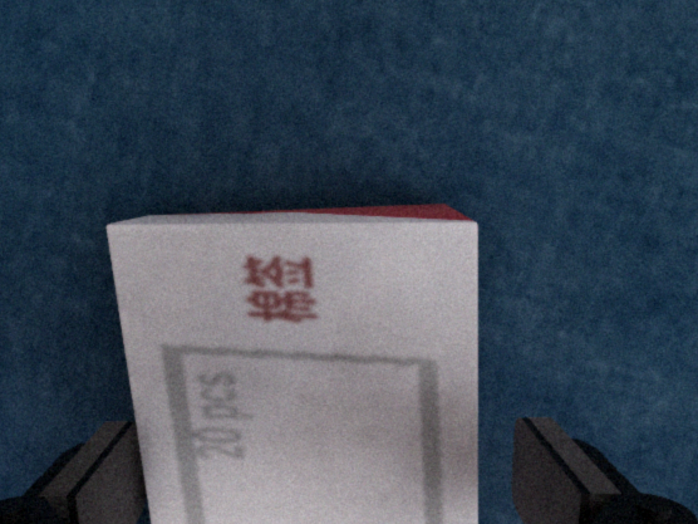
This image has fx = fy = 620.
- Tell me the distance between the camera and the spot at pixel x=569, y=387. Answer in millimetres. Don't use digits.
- one hundred sixty-nine millimetres
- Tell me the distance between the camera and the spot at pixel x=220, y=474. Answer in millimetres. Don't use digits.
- one hundred thirty-four millimetres
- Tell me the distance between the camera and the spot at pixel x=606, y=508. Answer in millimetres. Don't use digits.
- ninety-seven millimetres
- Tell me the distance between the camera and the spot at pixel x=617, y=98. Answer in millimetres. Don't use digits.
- one hundred fifty-nine millimetres
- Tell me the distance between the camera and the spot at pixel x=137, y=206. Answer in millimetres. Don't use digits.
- one hundred fifty-nine millimetres
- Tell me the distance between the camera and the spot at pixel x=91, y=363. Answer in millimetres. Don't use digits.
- one hundred sixty-four millimetres
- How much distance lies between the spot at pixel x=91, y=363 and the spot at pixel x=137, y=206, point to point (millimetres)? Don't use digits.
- forty-five millimetres
